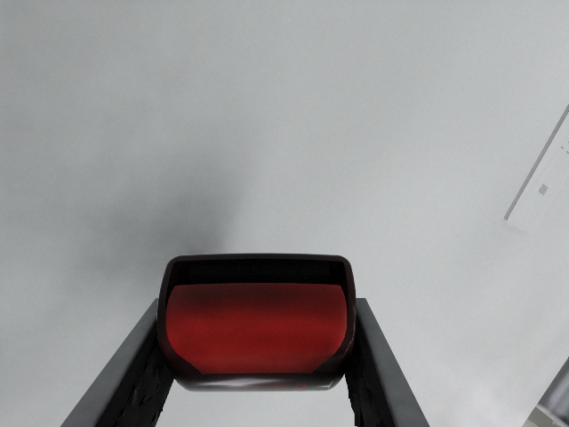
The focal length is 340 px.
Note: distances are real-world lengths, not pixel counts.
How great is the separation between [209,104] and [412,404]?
11.2 cm

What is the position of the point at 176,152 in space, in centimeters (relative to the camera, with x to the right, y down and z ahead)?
(-4.1, -2.3, 12.8)

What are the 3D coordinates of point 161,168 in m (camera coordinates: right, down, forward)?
(-0.046, -0.017, 0.127)

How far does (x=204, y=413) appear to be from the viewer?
194 millimetres

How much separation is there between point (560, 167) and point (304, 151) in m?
0.285

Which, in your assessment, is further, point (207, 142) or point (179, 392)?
point (179, 392)

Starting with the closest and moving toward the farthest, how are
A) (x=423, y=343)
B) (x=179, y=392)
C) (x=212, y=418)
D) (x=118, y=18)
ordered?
(x=118, y=18), (x=179, y=392), (x=212, y=418), (x=423, y=343)

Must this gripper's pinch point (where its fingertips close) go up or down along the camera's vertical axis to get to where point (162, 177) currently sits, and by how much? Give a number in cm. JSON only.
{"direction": "up", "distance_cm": 5.1}

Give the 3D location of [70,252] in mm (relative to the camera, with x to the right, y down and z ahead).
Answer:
(-77, 14, 122)

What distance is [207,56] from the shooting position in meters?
0.120

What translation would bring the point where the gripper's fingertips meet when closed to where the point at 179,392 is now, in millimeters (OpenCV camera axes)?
(-48, 57, 72)

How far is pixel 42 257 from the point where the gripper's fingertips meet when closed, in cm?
8.1

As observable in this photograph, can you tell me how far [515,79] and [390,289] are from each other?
0.163 m

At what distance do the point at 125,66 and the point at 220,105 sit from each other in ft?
0.112

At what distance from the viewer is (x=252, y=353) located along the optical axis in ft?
0.262

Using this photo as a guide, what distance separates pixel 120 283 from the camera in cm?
13.7

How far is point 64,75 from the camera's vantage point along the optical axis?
0.102 metres

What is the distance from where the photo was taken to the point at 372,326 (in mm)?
90

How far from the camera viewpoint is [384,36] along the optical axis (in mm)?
156

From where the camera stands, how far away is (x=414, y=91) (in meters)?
0.180

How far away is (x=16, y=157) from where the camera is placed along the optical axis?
0.104 meters

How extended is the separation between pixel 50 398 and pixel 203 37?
155 mm

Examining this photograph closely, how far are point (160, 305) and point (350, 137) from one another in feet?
0.404

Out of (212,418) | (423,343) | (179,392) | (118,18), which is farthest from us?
(423,343)

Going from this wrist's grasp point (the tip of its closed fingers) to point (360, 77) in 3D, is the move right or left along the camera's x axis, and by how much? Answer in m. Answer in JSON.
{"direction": "right", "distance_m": 0.043}

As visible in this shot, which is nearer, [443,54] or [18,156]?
[18,156]
